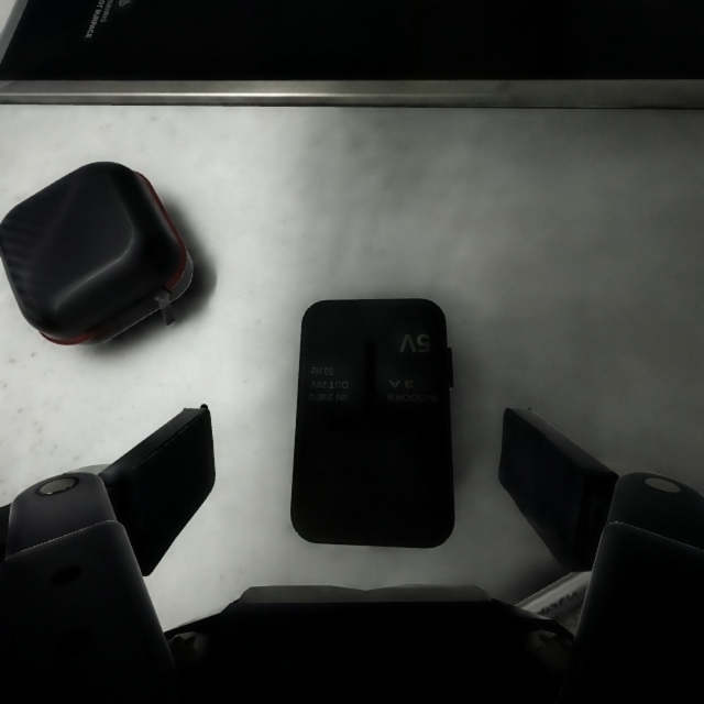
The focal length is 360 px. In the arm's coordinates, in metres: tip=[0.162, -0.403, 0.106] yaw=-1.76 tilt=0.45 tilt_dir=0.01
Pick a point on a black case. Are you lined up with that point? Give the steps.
Black case: at (103, 216)
Going straight down, the gripper lands at: (363, 430)
Gap right in the image ≈ -0.104 m
Gap up in the image ≈ 0.085 m
Image right, in the arm's axes = (cos(yaw), sin(yaw)) = (cos(-1.76), sin(-1.76)) = (-0.188, -0.982)
Image up, in the arm's axes = (-sin(yaw), cos(yaw)) = (0.982, -0.188)
Move = gap right * image right + gap up * image up = -0.104 * (-0.188, -0.982) + 0.085 * (0.982, -0.188) = (0.103, 0.086) m
Target = tip + move = (0.162, -0.403) + (0.103, 0.086) = (0.265, -0.317) m
Length of the move = sqrt(0.103^2 + 0.086^2) = 0.134 m
Lined up (within 0.02 m)? 0.134 >= 0.02, so no
